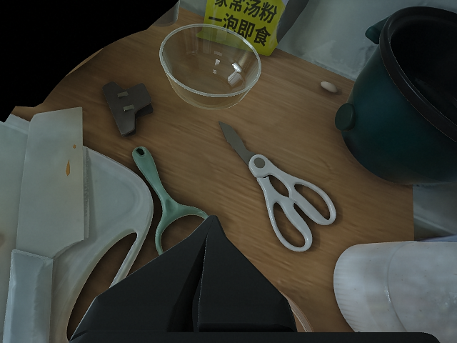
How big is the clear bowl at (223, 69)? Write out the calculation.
Actual size ≈ 12.4 cm
Edge pixels: (174, 30), (242, 97)
Size in the image = √((242 − 174)² + (97 − 30)²) = 95 px
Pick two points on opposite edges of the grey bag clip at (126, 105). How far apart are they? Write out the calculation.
Actual size ≈ 5.0 cm
Edge pixels: (112, 112), (150, 96)
Size in the image = √((150 − 112)² + (112 − 96)²) = 41 px
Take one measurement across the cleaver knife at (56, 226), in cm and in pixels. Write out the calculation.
Actual size ≈ 5.5 cm
Edge pixels: (18, 221), (84, 230)
Size in the image = √((84 − 18)² + (230 − 221)²) = 67 px
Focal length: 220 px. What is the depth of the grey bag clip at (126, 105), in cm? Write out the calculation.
Depth = focal length × actual size ÷ size in the image = 220 × 5.0 ÷ 41 = 26.8 cm
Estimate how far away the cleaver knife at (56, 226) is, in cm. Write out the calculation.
Depth = focal length × actual size ÷ size in the image = 220 × 5.5 ÷ 67 = 18.1 cm
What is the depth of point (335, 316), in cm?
22.4
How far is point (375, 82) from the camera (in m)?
0.23
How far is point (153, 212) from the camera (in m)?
0.23
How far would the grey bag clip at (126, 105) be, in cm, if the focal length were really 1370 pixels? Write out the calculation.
Depth = focal length × actual size ÷ size in the image = 1370 × 5.0 ÷ 41 = 167.1 cm
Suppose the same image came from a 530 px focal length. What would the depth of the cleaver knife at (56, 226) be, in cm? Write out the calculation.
Depth = focal length × actual size ÷ size in the image = 530 × 5.5 ÷ 67 = 43.5 cm
